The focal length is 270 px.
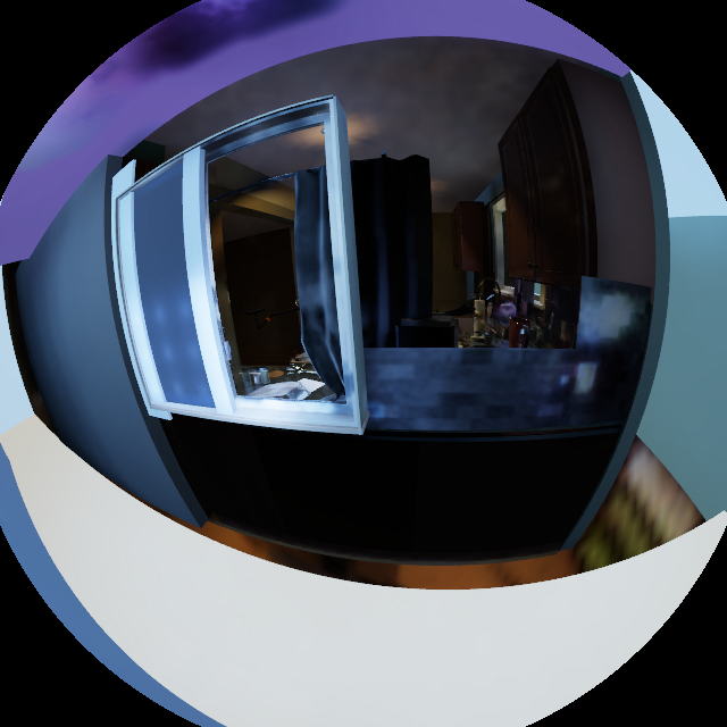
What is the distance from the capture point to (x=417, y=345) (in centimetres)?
86.6

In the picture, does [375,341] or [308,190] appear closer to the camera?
[308,190]

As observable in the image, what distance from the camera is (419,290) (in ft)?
2.67

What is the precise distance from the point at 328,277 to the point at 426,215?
1.211ft

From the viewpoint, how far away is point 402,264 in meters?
0.83

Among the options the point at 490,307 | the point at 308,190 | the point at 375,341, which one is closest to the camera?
the point at 308,190

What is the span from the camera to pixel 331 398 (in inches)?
45.30

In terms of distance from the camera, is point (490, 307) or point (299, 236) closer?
point (299, 236)

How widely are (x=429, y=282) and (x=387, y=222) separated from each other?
23.1 centimetres

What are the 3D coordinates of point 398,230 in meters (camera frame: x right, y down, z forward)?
(0.108, -0.416, 0.781)

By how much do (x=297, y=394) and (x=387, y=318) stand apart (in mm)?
545

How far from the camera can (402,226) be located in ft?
2.55

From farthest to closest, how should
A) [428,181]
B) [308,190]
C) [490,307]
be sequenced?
[490,307] > [308,190] > [428,181]

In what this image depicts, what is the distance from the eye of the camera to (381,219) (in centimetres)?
75.2

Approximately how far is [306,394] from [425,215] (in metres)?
0.87

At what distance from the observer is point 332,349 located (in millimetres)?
955

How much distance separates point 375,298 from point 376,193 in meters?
0.34

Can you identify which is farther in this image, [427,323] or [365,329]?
[365,329]

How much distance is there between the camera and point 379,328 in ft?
3.04

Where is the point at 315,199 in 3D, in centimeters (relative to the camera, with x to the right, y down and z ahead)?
(-15.9, -54.1, 78.3)

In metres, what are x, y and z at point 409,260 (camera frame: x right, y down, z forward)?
(0.143, -0.319, 0.802)

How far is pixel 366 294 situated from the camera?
868mm

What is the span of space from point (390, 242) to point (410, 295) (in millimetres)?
182
